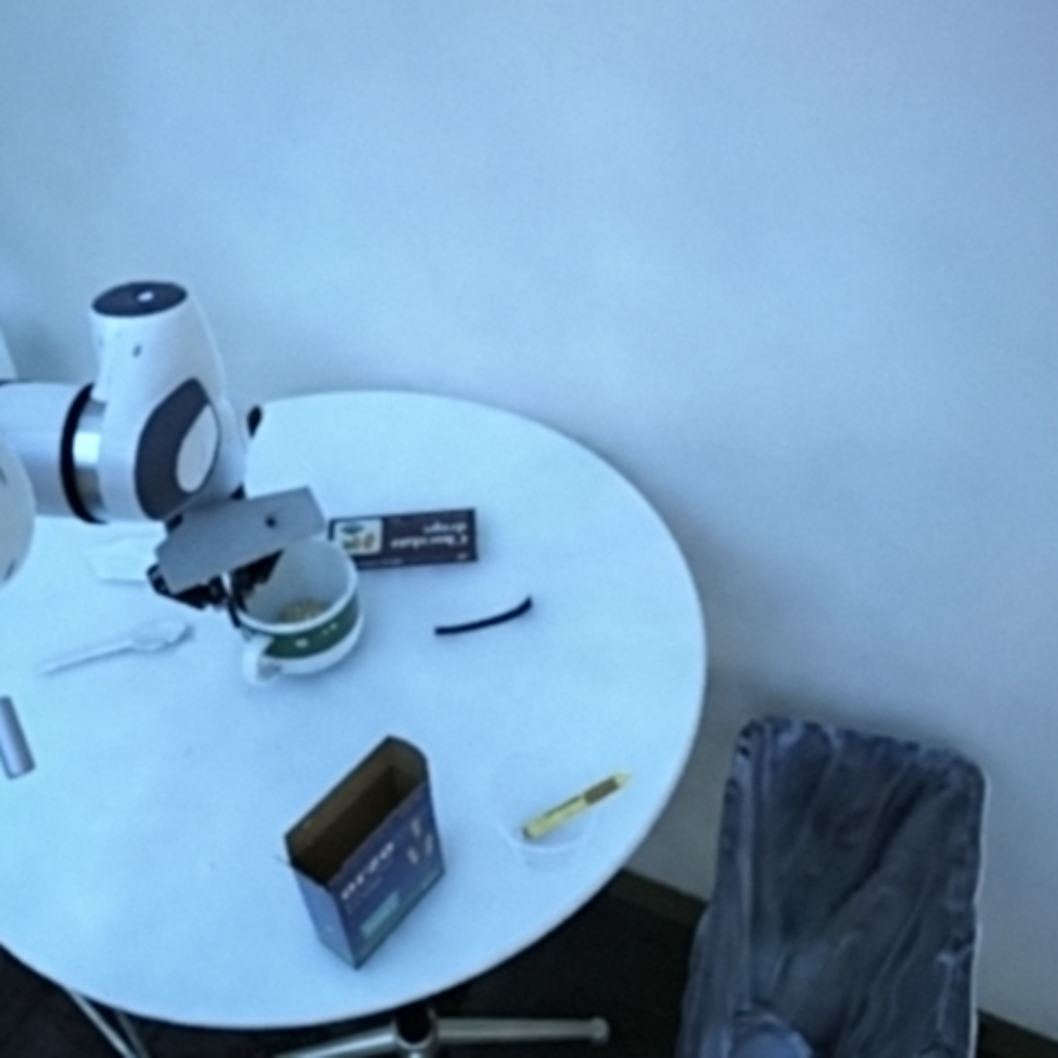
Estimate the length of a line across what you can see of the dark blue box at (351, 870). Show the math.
Real span: about 13.3 cm
Opposite edges: (308, 914), (431, 791)
Span in the image = sqrt((431 - 308)^2 + (914 - 791)^2) = 174 px
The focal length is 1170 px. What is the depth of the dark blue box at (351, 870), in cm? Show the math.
Distance = focal length * real span / span in the image = 1170 * 13.3 / 174 = 89.4 cm
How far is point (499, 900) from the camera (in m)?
0.929
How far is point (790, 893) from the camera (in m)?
1.556
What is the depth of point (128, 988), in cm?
90.8
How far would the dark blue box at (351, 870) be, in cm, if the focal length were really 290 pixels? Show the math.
Distance = focal length * real span / span in the image = 290 * 13.3 / 174 = 22.2 cm
